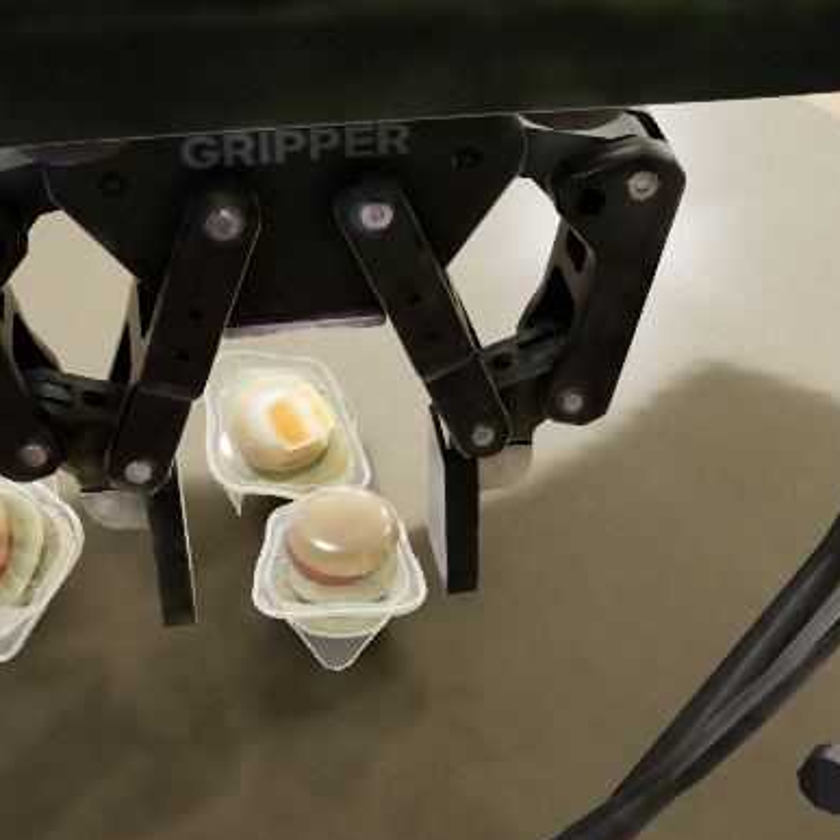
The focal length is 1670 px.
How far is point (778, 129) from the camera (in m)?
0.568
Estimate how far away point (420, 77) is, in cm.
18.9
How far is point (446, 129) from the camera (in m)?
0.288
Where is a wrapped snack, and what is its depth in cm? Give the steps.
Location: (339, 576)
Edges: (273, 620), (399, 515)
Size in pixels = sqrt((399 - 273)**2 + (620 - 515)**2) = 164 px
Physical size ~ 3.5 cm
Depth = focal length * physical size / size in pixels = 1670 * 3.5 / 164 = 35.6 cm
